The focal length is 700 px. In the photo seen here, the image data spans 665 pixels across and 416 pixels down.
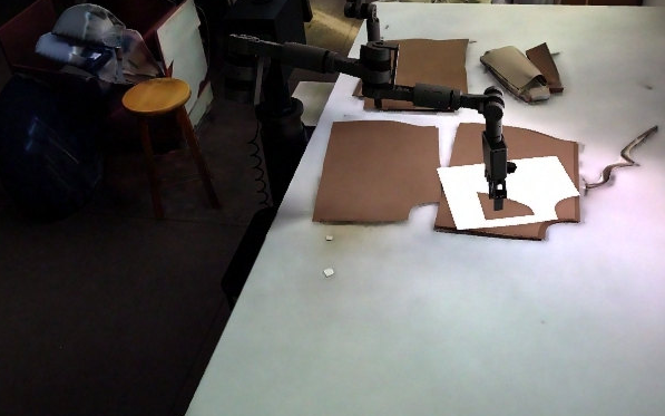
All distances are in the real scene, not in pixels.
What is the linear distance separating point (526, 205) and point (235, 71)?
895mm

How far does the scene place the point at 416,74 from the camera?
2.658 metres

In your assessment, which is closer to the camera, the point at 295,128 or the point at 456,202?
the point at 456,202

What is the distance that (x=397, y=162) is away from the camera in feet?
7.296

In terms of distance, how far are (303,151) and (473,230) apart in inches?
28.09

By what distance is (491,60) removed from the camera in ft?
8.567

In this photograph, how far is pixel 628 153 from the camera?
215.0 cm

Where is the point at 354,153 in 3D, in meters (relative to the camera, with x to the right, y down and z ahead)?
(0.073, -0.179, 2.287)

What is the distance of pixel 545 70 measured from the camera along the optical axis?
99.73 inches

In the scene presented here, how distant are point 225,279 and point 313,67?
117.8cm

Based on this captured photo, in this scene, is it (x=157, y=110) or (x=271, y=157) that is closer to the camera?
(x=271, y=157)

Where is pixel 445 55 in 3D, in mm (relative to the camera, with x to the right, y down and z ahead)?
(441, -598, 2741)

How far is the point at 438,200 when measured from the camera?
2.055 m

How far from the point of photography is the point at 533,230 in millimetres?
1911

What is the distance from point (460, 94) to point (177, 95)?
70.71 inches

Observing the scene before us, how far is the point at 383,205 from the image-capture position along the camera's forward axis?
6.731 feet

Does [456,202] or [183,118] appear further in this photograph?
[183,118]

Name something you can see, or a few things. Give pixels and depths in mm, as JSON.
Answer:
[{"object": "twisted strip", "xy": [624, 160], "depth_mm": 2126}, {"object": "white card template", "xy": [525, 185], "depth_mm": 2064}, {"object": "round stool", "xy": [135, 100], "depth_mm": 3128}, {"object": "brown garment panel", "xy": [516, 145], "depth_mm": 2234}]
